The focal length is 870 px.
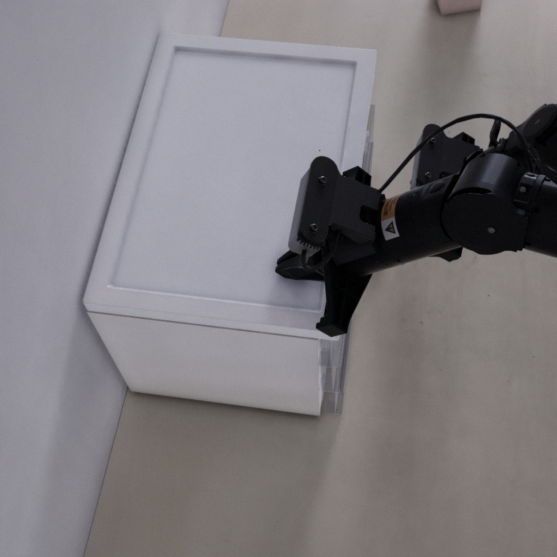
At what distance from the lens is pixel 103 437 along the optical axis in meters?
0.971

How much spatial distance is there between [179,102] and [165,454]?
0.397 metres

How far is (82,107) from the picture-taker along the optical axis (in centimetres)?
78.5

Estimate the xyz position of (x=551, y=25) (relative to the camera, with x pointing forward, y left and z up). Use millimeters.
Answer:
(1275, -400, 371)

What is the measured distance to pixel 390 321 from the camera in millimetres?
1065

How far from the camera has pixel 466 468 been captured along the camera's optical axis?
97.5 cm

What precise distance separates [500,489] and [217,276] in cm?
40.3

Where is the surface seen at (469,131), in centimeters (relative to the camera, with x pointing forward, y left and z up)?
(119.2, -26.1, 20.1)

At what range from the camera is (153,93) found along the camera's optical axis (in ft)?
3.109

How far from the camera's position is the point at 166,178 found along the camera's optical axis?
0.899 m

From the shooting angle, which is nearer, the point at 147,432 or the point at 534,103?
the point at 147,432

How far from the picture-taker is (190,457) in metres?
0.997

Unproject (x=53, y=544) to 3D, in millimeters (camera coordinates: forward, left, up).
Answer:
(850, 220, -260)

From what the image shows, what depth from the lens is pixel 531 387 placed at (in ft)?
3.332

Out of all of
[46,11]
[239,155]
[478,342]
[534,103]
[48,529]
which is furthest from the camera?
[534,103]

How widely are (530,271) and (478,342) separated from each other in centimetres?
12.1

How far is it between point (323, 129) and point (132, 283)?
259 mm

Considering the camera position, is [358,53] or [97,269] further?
[358,53]

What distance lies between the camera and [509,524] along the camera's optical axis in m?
0.944

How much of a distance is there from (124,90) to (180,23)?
21.8 centimetres

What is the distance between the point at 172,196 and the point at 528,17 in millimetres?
689

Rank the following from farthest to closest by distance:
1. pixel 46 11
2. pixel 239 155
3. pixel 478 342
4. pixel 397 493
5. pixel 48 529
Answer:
pixel 478 342
pixel 397 493
pixel 239 155
pixel 48 529
pixel 46 11

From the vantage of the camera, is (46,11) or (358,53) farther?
(358,53)
